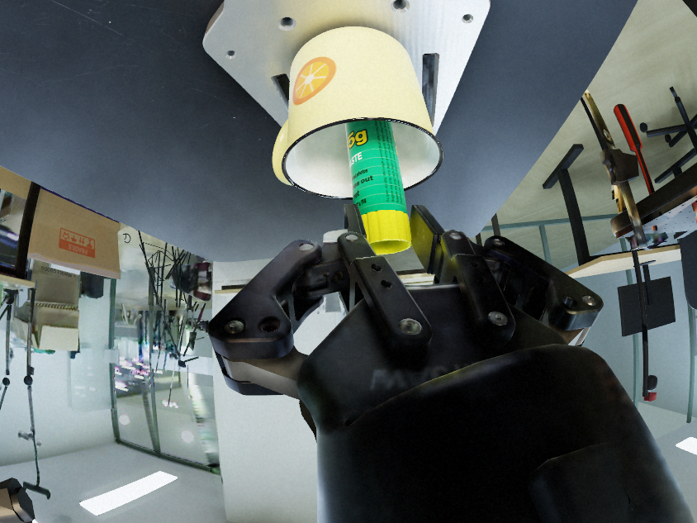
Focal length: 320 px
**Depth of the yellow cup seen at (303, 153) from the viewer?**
20.5 cm

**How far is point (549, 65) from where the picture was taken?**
21.0 cm

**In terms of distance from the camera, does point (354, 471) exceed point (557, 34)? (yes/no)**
no

